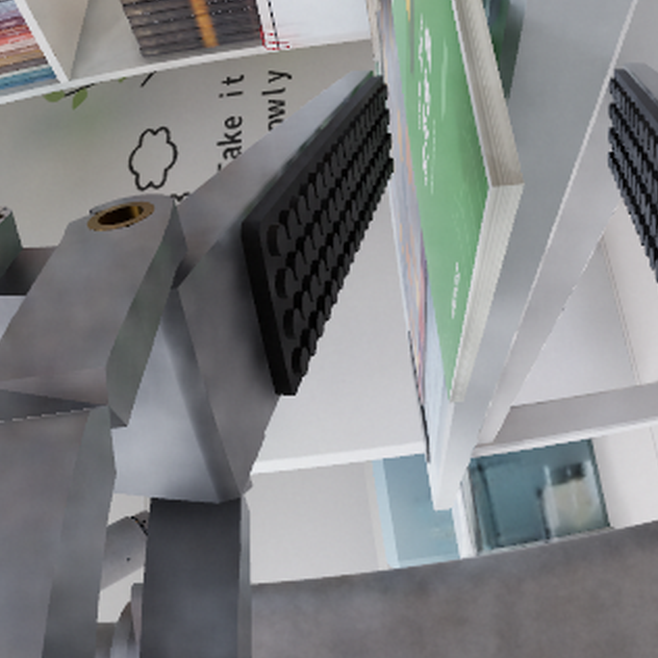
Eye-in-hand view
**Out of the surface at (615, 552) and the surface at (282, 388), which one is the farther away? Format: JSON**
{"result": "surface at (615, 552)"}

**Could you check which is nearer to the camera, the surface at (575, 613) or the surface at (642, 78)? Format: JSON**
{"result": "surface at (642, 78)"}

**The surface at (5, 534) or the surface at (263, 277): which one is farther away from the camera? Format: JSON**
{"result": "surface at (263, 277)"}

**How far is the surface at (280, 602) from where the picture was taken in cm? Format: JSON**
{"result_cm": 35.6}

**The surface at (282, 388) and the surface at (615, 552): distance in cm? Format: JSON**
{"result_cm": 32.7}

